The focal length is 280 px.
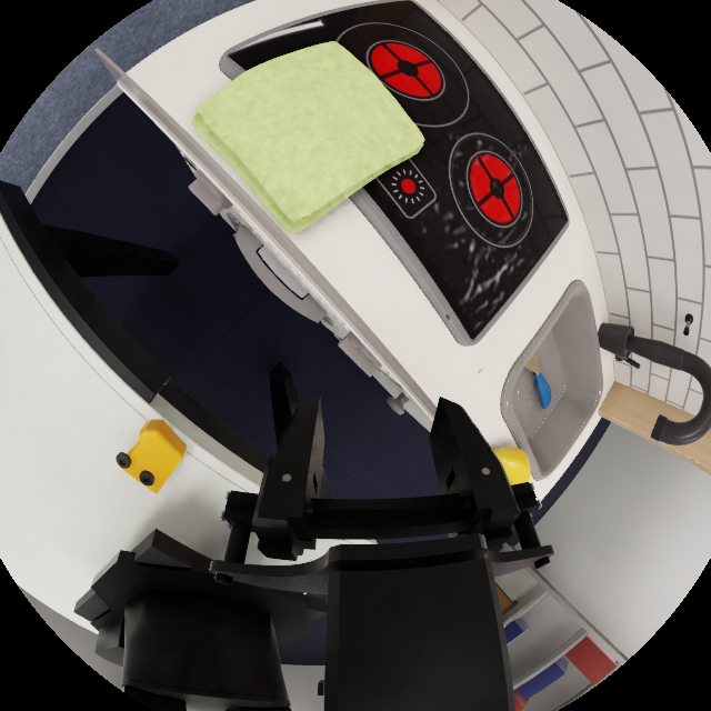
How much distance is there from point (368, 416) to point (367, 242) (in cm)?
69.8

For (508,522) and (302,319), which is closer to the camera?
(508,522)

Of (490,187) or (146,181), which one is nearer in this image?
(490,187)

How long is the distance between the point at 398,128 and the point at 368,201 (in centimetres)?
5.4

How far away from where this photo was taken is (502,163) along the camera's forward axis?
171 mm

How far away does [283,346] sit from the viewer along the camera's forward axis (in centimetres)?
68.3

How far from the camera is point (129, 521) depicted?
5.63 inches

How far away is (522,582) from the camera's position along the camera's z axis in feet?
3.66

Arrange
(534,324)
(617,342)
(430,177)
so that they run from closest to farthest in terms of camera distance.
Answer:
(430,177) < (534,324) < (617,342)

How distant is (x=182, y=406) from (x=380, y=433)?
0.73m

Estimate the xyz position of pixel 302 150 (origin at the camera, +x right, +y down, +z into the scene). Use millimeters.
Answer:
(-28, -110, 122)

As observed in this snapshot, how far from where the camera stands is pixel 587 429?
35.2cm

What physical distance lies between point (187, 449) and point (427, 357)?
17.5 cm

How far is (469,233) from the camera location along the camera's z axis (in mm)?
178

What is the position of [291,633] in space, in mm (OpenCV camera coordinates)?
(-49, 215, 138)

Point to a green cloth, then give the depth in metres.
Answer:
(307,103), 0.111 metres

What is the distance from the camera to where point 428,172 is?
0.16m

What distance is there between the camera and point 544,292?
22.7 centimetres
